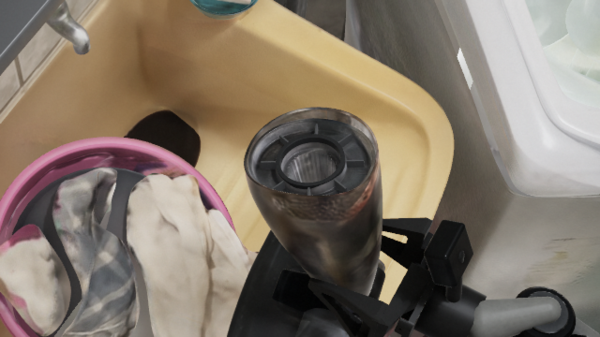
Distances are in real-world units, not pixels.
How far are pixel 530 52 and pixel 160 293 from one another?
0.476m

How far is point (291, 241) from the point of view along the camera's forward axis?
3.563ft

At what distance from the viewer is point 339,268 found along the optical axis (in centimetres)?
110.9

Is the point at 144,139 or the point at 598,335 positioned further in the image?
the point at 144,139

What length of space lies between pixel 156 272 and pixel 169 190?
0.106 m

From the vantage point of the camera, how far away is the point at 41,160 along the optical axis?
51.80 inches

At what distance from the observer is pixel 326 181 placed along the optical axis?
1.048 metres

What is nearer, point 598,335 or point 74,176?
point 598,335

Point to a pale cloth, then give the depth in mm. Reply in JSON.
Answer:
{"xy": [46, 284], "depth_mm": 1276}

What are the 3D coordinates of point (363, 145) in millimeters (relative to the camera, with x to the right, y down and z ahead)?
(54, -20, 1082)

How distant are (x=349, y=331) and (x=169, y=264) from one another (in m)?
0.233

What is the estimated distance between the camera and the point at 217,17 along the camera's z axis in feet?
4.775

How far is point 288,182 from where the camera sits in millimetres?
1053

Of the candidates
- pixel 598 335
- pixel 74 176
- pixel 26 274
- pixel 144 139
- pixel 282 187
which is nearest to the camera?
pixel 282 187

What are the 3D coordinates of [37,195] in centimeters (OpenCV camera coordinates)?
(-27.9, 2.8, 134.1)

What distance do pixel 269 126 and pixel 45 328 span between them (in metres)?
0.349

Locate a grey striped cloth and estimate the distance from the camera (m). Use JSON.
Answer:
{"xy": [108, 258], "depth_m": 1.259}

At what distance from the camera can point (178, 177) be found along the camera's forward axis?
4.460 feet

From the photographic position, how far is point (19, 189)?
1.301 m
